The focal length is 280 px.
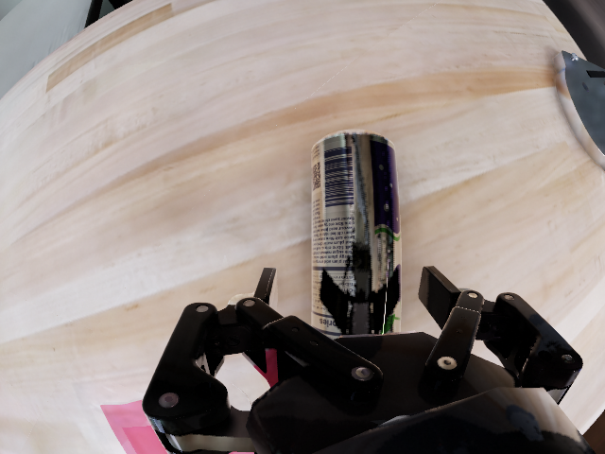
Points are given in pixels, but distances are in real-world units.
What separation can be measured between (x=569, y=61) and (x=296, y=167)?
0.40 metres

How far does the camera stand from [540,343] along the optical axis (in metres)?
0.07

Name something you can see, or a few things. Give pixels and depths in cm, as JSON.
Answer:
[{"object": "slim drink can", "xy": [341, 202], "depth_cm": 14.2}]

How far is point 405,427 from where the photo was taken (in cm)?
3.2

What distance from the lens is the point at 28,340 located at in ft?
0.57

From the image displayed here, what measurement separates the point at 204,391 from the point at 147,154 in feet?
0.64

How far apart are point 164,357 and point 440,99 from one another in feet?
0.85

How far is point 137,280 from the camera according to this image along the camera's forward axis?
18.5 cm

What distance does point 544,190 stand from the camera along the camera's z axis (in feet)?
0.65

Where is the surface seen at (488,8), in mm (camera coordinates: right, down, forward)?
(245, -287, 228)

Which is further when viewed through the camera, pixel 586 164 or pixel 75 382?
pixel 586 164

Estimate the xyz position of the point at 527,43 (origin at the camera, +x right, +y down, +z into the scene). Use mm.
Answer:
(294, -240, 223)

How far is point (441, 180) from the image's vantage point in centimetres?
19.6

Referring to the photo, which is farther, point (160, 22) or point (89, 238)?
point (160, 22)

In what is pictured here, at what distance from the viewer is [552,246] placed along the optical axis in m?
0.19

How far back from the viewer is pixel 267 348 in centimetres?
9.0

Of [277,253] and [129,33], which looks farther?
[129,33]

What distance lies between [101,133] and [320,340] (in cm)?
25.6
